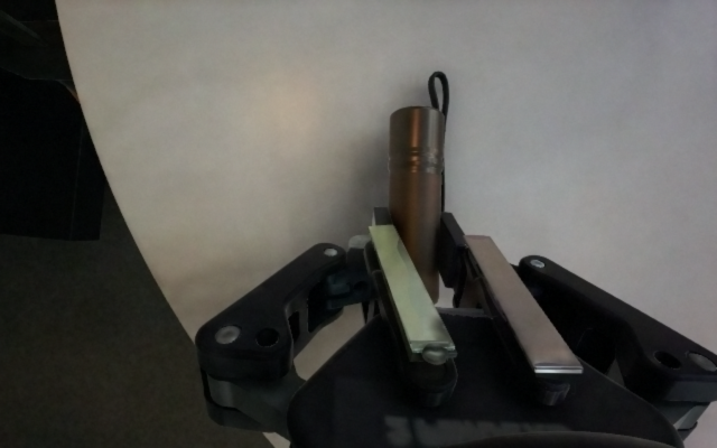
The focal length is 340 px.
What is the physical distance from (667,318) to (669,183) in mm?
77

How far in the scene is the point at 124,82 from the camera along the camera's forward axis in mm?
188

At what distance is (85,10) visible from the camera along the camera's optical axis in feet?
0.61

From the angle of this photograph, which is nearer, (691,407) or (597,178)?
(691,407)

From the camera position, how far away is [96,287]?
0.91m

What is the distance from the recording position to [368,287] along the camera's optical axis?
0.13 metres

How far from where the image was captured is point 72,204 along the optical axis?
0.74 metres

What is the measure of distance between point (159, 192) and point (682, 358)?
223 millimetres

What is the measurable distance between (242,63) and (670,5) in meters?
0.24

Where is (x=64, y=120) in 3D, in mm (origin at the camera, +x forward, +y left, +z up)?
(739, 638, 225)

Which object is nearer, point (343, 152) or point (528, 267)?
point (528, 267)

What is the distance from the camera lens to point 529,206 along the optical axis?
192 mm

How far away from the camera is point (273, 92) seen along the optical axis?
189mm

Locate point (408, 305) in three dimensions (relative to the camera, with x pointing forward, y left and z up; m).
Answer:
(0.085, -0.012, -0.020)

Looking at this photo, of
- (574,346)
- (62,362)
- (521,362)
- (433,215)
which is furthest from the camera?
(62,362)

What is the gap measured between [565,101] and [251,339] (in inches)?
8.06

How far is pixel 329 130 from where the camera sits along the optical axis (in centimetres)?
19.0
